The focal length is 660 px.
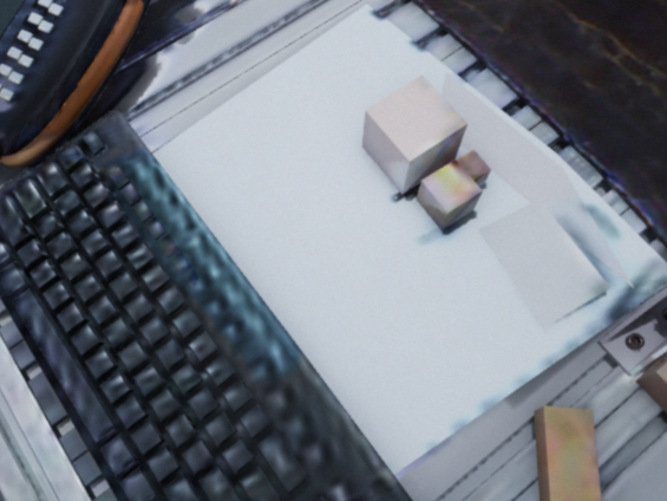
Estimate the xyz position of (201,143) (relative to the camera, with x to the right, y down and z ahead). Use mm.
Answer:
(-102, -82, 497)

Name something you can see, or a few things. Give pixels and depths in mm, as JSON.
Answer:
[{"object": "computer keyboard", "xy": [108, 292], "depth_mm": 433}, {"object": "larger wooden block", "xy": [425, 132], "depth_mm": 444}]

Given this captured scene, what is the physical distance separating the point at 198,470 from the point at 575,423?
0.226 m

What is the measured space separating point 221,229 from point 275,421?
0.145 m

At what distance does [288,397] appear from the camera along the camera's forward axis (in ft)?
1.322

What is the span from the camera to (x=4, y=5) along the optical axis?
453 millimetres

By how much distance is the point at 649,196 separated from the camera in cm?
48.0

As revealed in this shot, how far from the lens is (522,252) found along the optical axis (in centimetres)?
46.5

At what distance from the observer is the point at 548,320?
17.55 inches

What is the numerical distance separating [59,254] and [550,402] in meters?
0.342

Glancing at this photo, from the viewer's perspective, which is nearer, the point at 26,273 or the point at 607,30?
the point at 26,273

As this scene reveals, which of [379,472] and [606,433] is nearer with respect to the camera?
[379,472]

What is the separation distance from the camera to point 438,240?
0.469 meters

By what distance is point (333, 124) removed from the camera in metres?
0.504

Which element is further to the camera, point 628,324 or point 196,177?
point 196,177

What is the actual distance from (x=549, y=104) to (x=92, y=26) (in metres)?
0.344

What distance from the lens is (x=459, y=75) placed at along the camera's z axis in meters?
0.530

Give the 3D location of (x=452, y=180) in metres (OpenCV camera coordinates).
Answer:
(0.082, -0.048, 0.453)
